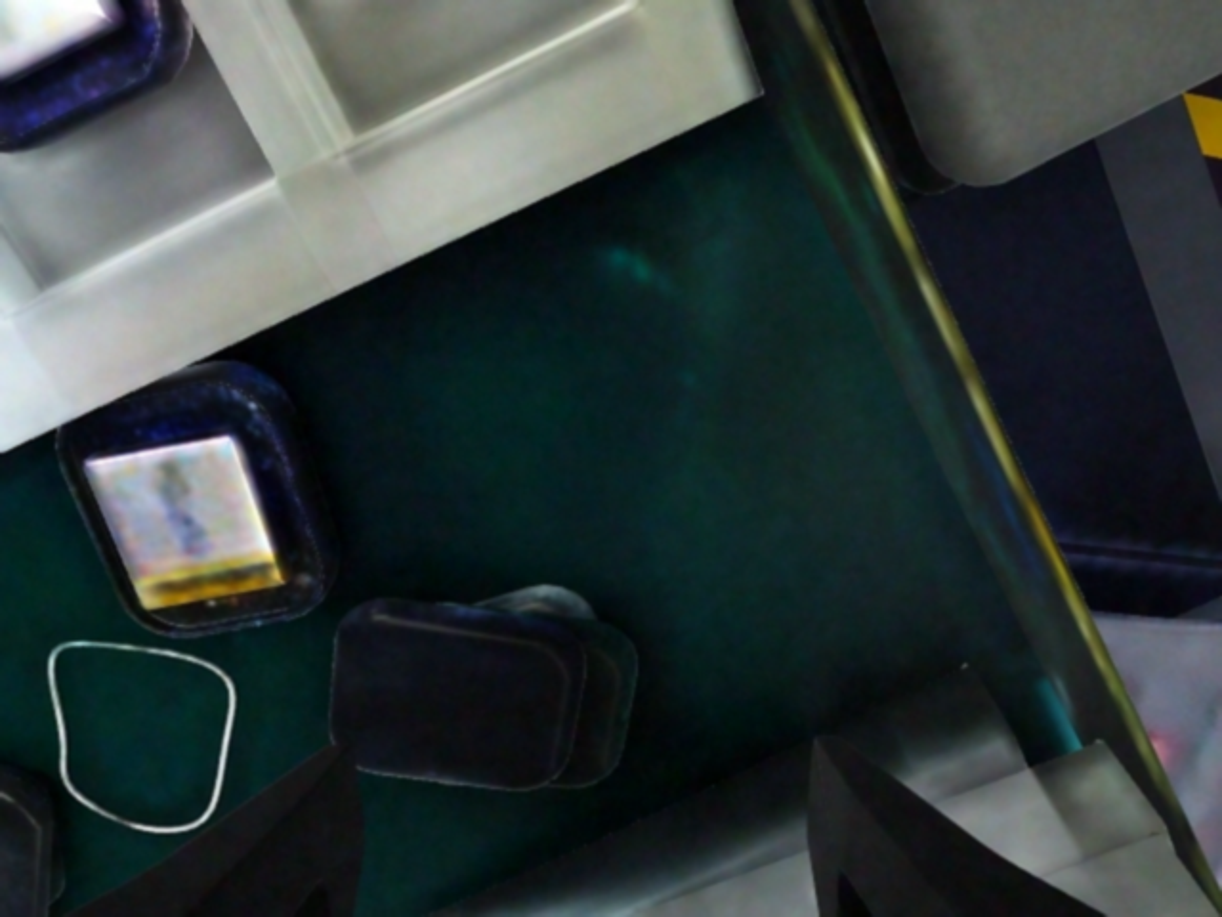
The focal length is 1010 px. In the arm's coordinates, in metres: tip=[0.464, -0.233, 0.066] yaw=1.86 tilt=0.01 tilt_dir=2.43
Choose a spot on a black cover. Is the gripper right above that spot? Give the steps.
Black cover: at (436, 675)
Spot straight below the gripper: (587, 506)
Offset right in the picture ≈ -0.029 m
Offset up in the picture ≈ -0.027 m
Picture right, in the arm's axes = (cos(yaw), sin(yaw)) = (cos(1.86), sin(1.86)) = (-0.285, 0.958)
Picture up, in the arm's axes = (-sin(yaw), cos(yaw)) = (-0.958, -0.285)
Move = offset right × picture right + offset up × picture up = -0.029 × (-0.285, 0.958) + (-0.027) × (-0.958, -0.285) = (0.034, -0.020) m
Goal = tip + move = (0.464, -0.233) + (0.034, -0.020) = (0.498, -0.253) m
Distance to move = √(0.034² + (-0.020)²) = 0.039 m
Lined up (within 0.02 m)? 0.039 ≥ 0.02, so no
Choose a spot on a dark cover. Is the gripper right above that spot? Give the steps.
Dark cover: at (606, 648)
Spot straight below the gripper: (587, 506)
Offset right in the picture ≈ 0.002 m
Offset up in the picture ≈ -0.026 m
Picture right, in the arm's axes = (cos(yaw), sin(yaw)) = (cos(1.86), sin(1.86)) = (-0.285, 0.958)
Picture up, in the arm's axes = (-sin(yaw), cos(yaw)) = (-0.958, -0.285)
Move = offset right × picture right + offset up × picture up = 0.002 × (-0.285, 0.958) + (-0.026) × (-0.958, -0.285) = (0.024, 0.009) m
Goal = tip + move = (0.464, -0.233) + (0.024, 0.009) = (0.488, -0.224) m
Distance to move = √(0.024² + 0.009²) = 0.026 m
Lined up (within 0.02 m)? 0.026 ≥ 0.02, so no
